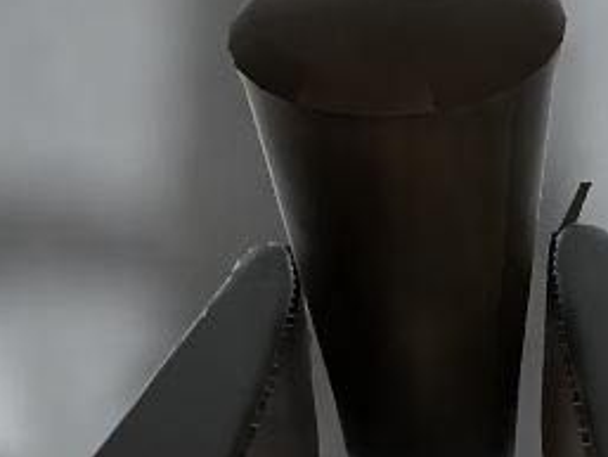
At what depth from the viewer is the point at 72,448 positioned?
14.7cm

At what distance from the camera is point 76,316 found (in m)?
0.139

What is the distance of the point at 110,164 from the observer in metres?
0.130

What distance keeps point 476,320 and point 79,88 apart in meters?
0.065

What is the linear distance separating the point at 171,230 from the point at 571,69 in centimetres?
4.5

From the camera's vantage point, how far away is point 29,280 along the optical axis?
0.138 m

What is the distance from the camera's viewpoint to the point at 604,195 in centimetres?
12.2

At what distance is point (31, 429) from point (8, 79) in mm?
42

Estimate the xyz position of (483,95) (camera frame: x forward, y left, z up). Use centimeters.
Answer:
(6.2, -0.9, 0.7)

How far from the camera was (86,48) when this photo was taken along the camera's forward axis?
4.90 inches

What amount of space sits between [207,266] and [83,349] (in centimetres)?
1.8

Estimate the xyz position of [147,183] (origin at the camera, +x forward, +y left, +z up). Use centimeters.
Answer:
(13.0, 1.6, 0.5)

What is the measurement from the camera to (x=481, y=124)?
63 mm

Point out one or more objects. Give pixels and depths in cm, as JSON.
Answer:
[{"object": "black handled chisel", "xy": [386, 219], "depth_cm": 6.7}]

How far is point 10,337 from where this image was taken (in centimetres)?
14.2
